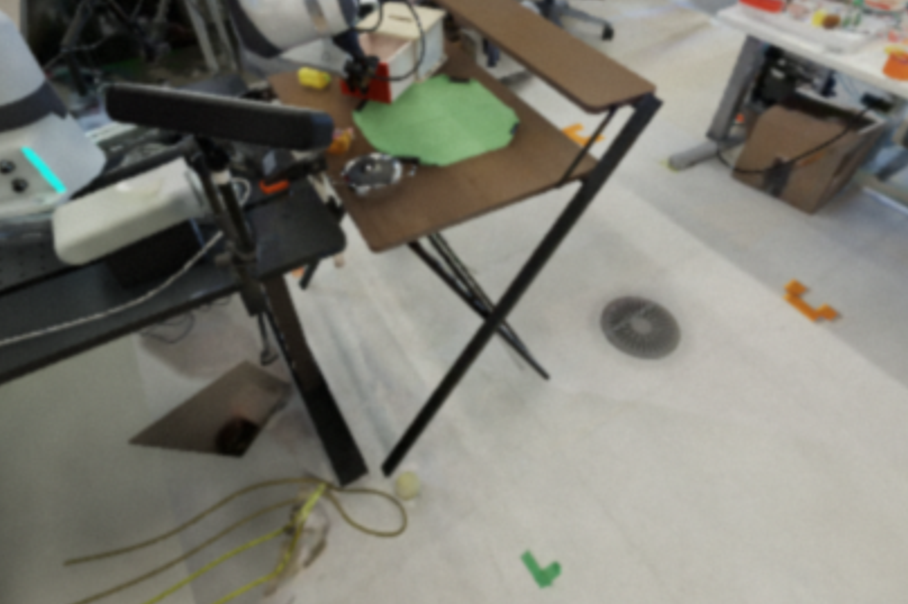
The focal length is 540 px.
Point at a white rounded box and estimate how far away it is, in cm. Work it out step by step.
Position in the image: (122, 227)
Opposite edges: (110, 170), (152, 280)
Apparent span = √((152 - 110)² + (280 - 170)²) = 118 px
Real span ≈ 14.9 cm
Distance from the camera = focal length × real span / apparent span = 540 × 14.9 / 118 = 68.2 cm
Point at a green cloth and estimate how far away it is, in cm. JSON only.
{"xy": [434, 111], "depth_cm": 110.5}
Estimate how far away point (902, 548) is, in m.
1.170
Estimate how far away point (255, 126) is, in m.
0.382
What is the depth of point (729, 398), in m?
1.427
